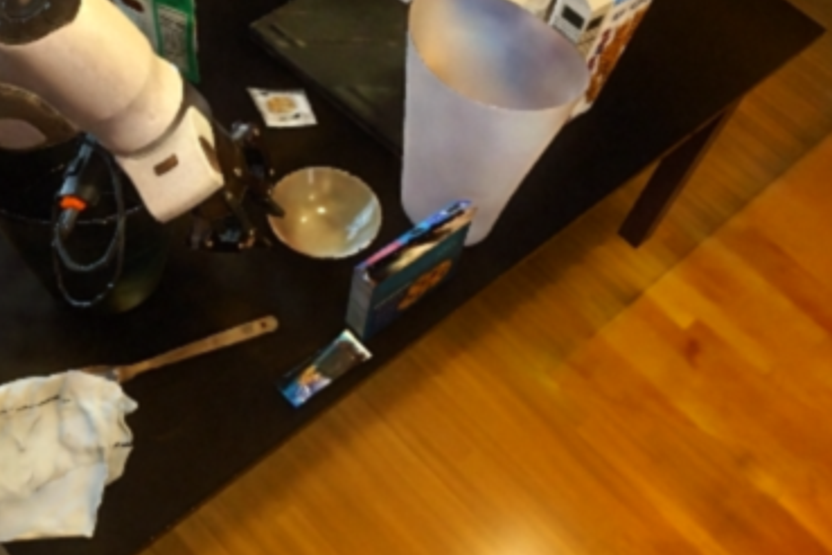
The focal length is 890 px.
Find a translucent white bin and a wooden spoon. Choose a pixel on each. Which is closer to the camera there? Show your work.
Translucent white bin: pixel (470, 111), depth ≈ 110.3 cm
Wooden spoon: pixel (219, 341), depth ≈ 121.4 cm
Comparison: 110.3 < 121.4
Closer to the camera: translucent white bin
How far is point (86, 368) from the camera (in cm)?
116.2
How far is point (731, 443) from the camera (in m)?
2.156
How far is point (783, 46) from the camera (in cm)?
173.8
